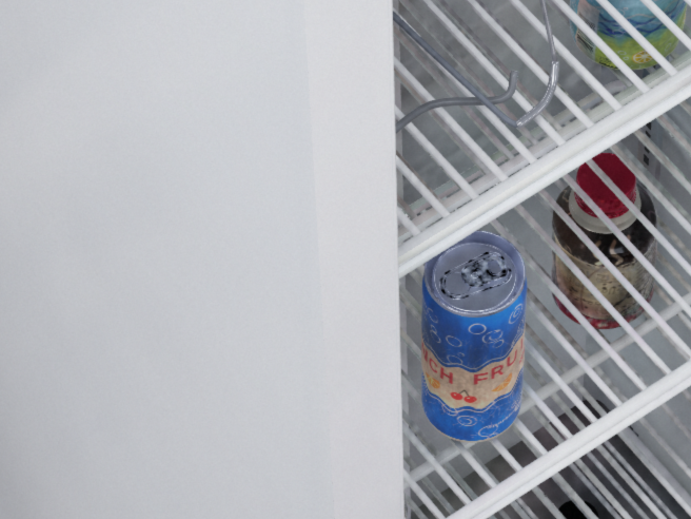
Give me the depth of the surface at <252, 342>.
~161 cm
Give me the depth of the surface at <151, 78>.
~153 cm
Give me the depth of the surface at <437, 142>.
~234 cm
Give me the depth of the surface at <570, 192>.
~219 cm
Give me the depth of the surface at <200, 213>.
~157 cm
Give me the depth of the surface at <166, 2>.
~146 cm
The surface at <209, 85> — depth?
~147 cm
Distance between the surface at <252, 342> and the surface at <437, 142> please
~74 cm
